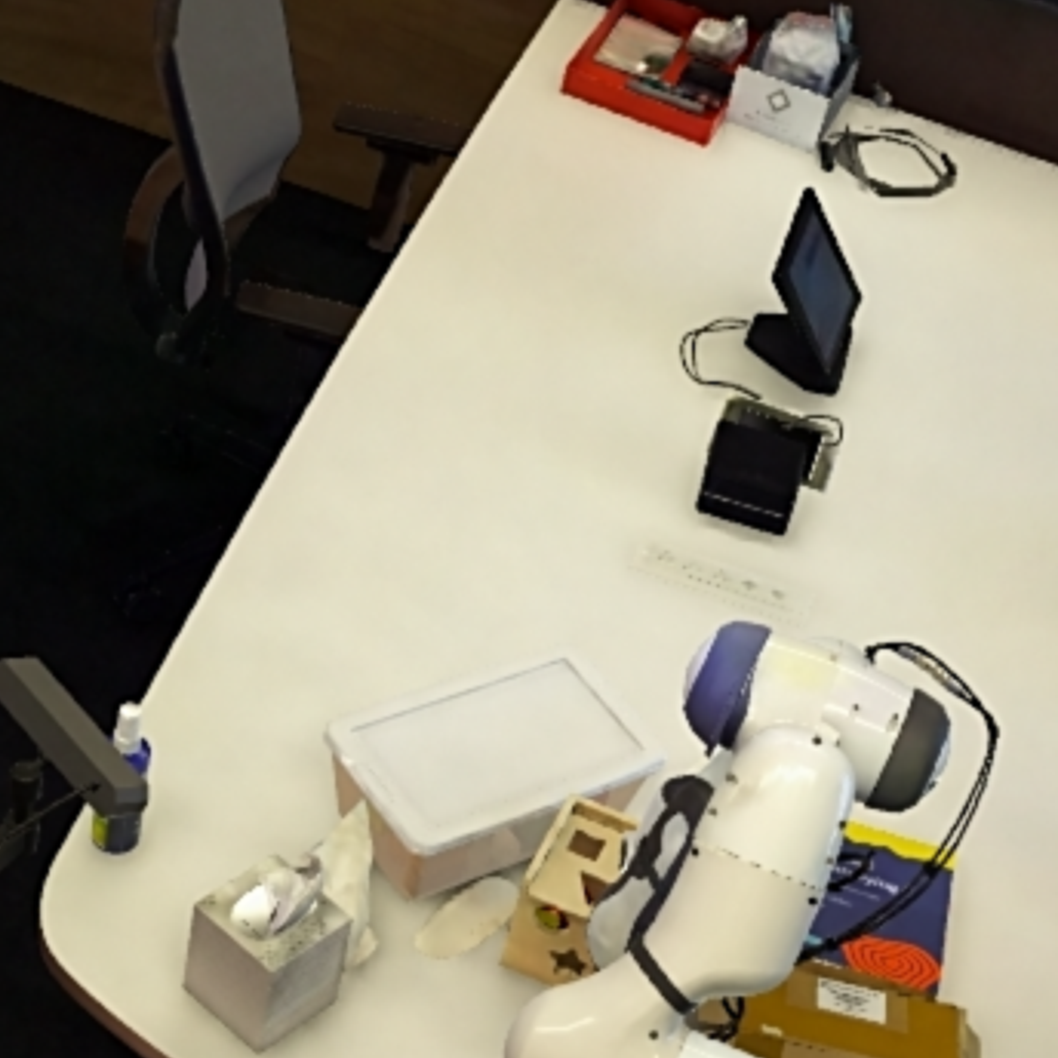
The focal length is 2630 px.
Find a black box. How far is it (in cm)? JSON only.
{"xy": [730, 487], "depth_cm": 338.1}
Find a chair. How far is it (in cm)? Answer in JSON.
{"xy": [275, 346], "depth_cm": 389.1}
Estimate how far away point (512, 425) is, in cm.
345.1
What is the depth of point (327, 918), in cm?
260.1
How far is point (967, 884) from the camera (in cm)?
304.5
